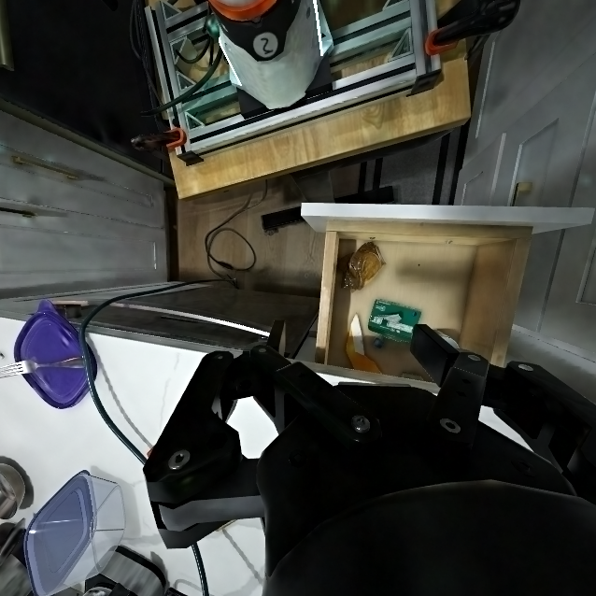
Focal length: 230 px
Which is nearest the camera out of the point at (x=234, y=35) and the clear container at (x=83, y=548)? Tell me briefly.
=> Closer: the point at (x=234, y=35)
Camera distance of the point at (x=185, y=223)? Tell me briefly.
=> Maybe 133.9 cm.
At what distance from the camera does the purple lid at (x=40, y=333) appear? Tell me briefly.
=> Roughly 42.5 cm from the viewpoint.
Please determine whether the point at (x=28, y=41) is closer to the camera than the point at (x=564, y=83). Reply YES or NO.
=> NO
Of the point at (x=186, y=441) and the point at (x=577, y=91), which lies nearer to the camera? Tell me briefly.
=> The point at (x=186, y=441) is closer.
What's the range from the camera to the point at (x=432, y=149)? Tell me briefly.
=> 102.0 cm or so.
